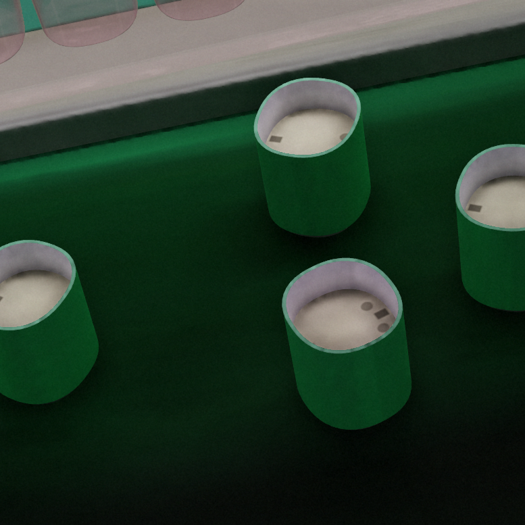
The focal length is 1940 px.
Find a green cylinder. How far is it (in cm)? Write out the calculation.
Pixel: (354, 382)
Edge pixels: (333, 258), (365, 428)
Size in the image = √((365 − 333)² + (428 − 258)²) = 173 px
True size ≈ 4.4 cm
Depth = focal length × true size ÷ size in the image = 1940 × 4.4 ÷ 173 = 49.3 cm
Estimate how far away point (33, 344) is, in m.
0.500
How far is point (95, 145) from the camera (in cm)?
58.6
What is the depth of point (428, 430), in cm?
49.7
